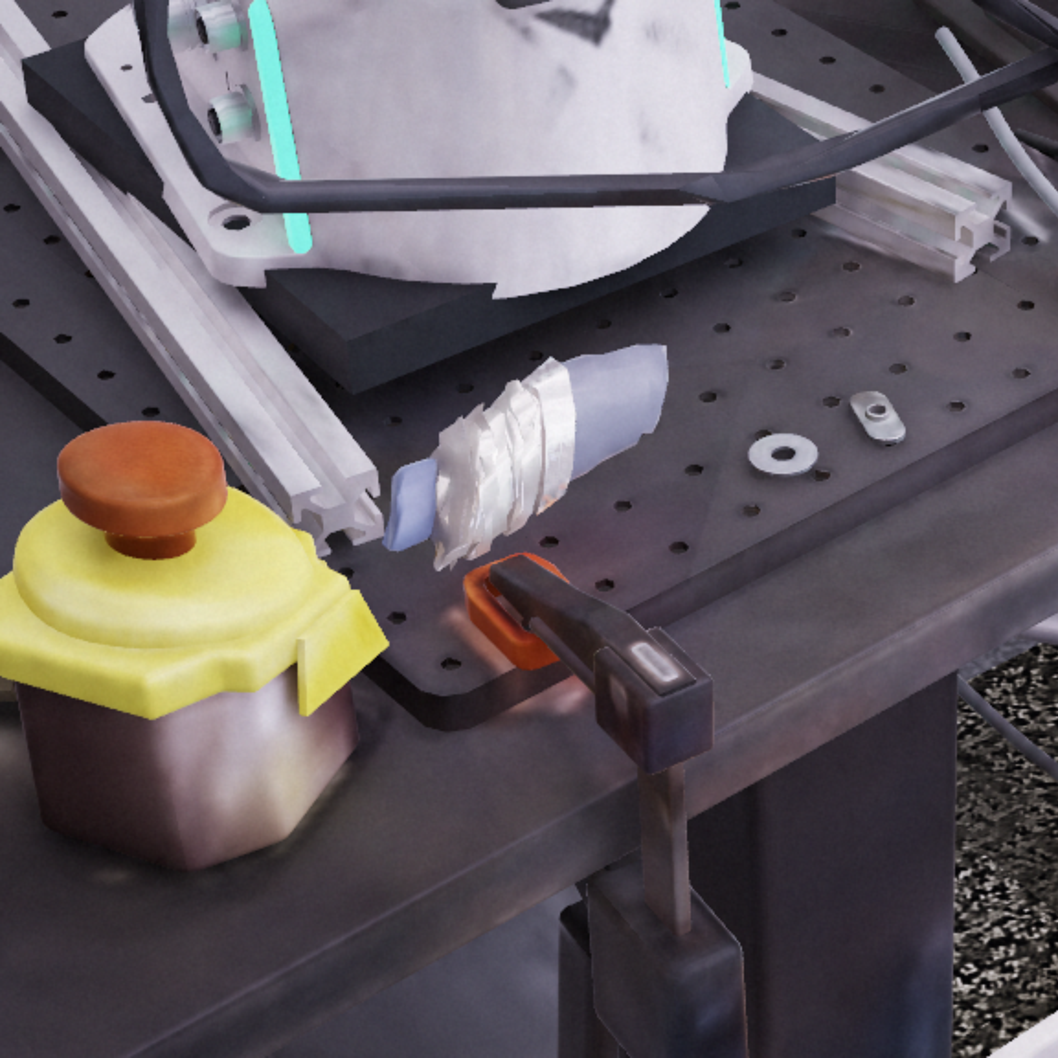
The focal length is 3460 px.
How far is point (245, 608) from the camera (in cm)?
84.2
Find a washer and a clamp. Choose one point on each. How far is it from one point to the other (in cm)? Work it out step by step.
Washer: at (790, 443), depth: about 97.7 cm
Clamp: at (630, 987), depth: about 91.6 cm
Offset in the image plane: about 15.2 cm
Depth offset = 97.7 - 91.6 = 6.1 cm
Total distance = sqrt(offset in the image plane^2 + depth offset^2) = sqrt(15.2^2 + 6.1^2) = 16.4 cm
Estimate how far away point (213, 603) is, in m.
0.84
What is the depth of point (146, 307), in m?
1.01
